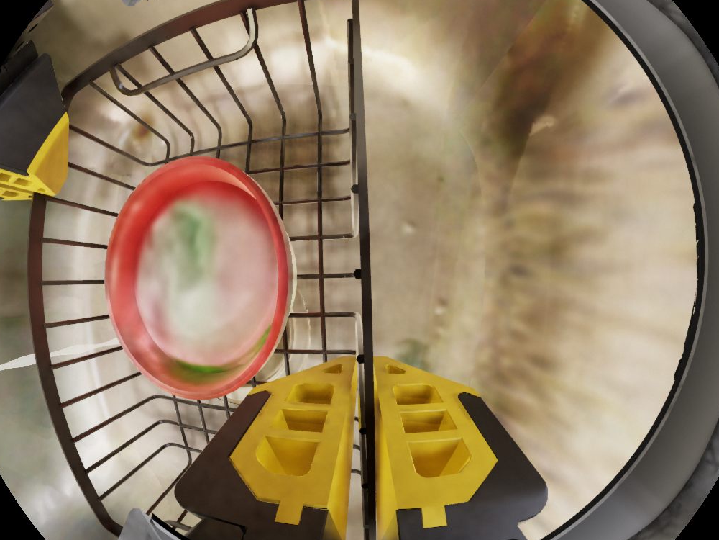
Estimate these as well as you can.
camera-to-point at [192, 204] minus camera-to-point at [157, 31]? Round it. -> 6 centimetres
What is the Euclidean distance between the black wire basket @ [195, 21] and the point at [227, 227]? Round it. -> 10 centimetres
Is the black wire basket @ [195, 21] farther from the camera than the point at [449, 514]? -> Yes
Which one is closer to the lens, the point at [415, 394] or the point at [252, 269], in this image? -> The point at [415, 394]
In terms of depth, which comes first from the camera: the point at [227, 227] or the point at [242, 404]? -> The point at [242, 404]
